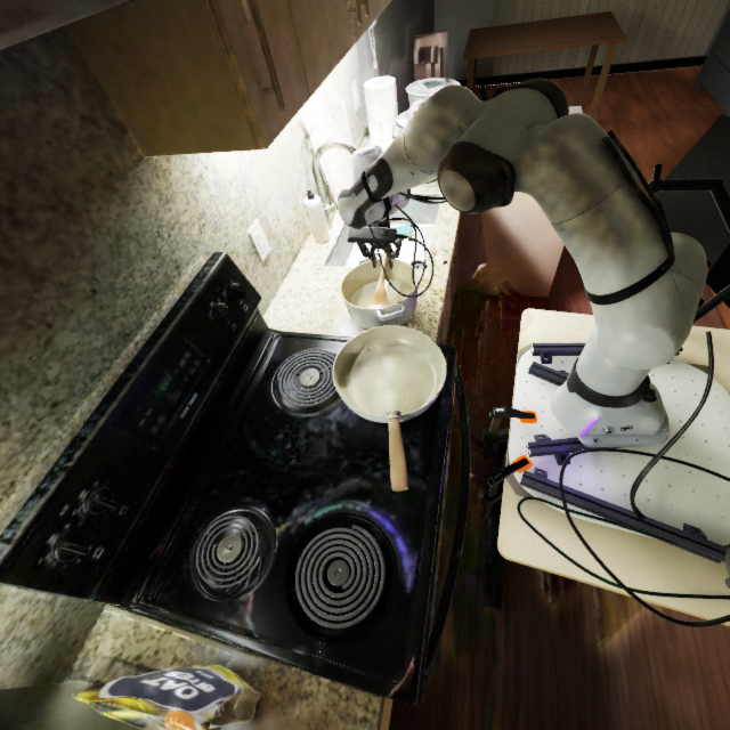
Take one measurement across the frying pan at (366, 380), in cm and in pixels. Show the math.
Actual size ~ 21.9 cm
Opposite edges: (334, 385), (419, 415)
Size in the image = sqrt((419 - 334)**2 + (415 - 385)**2) = 90 px
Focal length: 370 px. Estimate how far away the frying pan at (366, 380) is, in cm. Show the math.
Distance from the camera = focal length * actual size / size in the image = 370 * 21.9 / 90 = 90.0 cm
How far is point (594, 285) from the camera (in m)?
0.54
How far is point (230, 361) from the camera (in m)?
1.00
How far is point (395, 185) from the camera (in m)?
0.72
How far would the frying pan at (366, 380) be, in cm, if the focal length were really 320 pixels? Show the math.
Distance from the camera = focal length * actual size / size in the image = 320 * 21.9 / 90 = 77.9 cm
